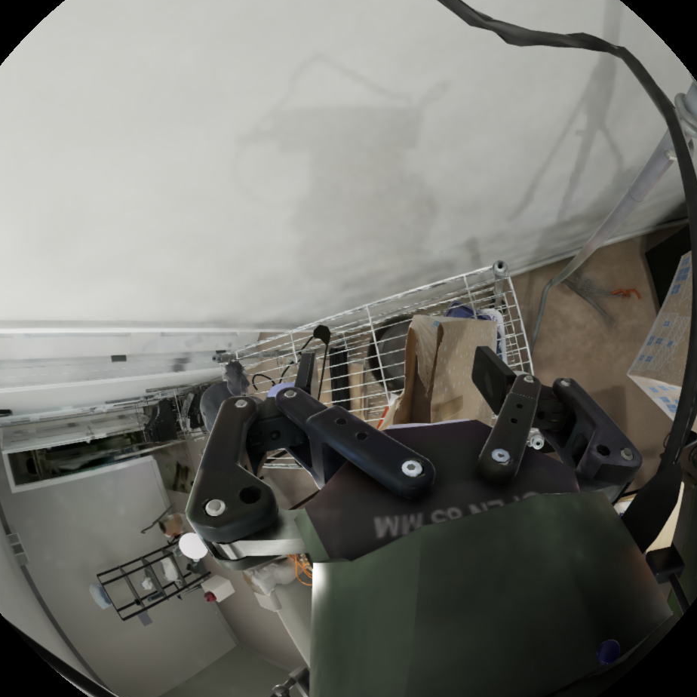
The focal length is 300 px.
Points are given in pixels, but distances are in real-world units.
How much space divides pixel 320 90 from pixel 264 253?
375 mm

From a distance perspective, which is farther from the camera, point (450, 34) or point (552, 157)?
point (552, 157)

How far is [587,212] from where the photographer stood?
688 millimetres

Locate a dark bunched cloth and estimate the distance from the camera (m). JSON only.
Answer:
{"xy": [237, 378], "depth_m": 0.884}

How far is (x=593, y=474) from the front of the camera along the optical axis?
0.07 metres

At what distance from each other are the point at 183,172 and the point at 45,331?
590 millimetres

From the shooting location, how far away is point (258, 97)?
0.21 m

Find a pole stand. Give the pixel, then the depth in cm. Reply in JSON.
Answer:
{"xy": [645, 180], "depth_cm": 21.9}

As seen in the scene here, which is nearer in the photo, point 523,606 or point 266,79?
point 523,606

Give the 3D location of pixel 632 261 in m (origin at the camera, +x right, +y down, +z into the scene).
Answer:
(1.490, -0.437, 1.036)

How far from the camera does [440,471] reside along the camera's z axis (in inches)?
3.01

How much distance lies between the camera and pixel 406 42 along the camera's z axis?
0.578ft

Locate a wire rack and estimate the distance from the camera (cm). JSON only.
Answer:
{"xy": [497, 271], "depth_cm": 55.1}

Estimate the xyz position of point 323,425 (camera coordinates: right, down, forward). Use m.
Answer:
(-0.007, 0.023, 0.088)

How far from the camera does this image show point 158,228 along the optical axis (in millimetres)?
363

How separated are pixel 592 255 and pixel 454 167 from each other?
4.365 ft

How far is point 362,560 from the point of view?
0.140 ft

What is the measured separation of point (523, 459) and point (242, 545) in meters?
0.08

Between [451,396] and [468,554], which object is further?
[451,396]

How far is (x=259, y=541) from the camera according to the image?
64 millimetres
